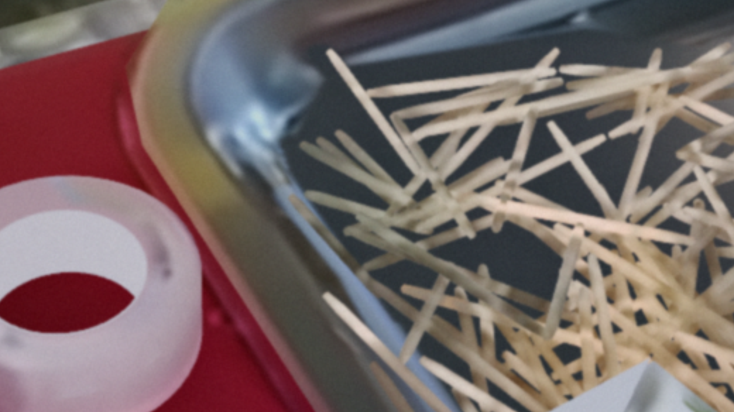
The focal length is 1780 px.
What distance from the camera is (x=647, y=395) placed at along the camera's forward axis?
14.2cm

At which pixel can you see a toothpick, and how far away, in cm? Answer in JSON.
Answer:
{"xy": [520, 88], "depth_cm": 33.0}

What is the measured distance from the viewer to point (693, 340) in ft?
0.931

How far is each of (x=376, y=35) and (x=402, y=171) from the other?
39 mm

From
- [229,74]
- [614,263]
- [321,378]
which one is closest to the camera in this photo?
[321,378]

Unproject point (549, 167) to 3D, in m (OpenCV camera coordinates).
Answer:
(0.033, -0.007, 0.319)

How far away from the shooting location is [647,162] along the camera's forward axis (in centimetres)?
32.8

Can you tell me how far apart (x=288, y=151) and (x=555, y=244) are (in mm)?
53

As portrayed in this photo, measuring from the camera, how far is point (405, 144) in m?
0.325

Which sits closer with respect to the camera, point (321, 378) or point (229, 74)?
point (321, 378)

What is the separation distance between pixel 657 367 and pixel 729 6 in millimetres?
231

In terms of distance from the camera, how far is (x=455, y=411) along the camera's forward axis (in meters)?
0.283

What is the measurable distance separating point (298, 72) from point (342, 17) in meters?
0.018

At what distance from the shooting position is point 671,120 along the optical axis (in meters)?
0.337

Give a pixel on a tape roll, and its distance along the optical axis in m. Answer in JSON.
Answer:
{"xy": [91, 378], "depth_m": 0.268}

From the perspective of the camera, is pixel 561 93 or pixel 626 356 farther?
pixel 561 93

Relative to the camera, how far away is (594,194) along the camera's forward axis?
12.29 inches

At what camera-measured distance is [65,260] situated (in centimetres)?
29.9

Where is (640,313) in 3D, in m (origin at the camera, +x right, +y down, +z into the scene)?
(0.046, 0.018, 0.301)
